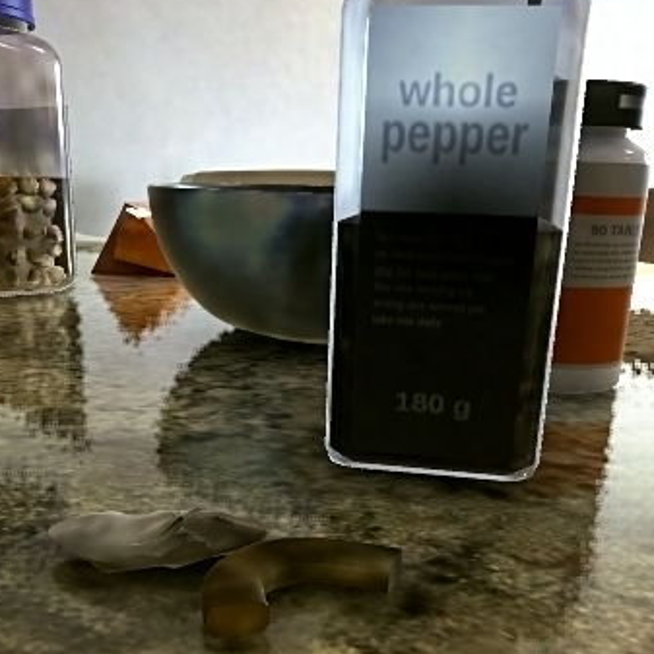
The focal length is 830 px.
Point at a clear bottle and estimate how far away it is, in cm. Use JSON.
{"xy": [505, 98], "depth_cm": 18.1}
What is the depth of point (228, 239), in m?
0.327
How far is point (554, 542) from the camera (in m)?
0.180
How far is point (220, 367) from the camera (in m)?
0.327
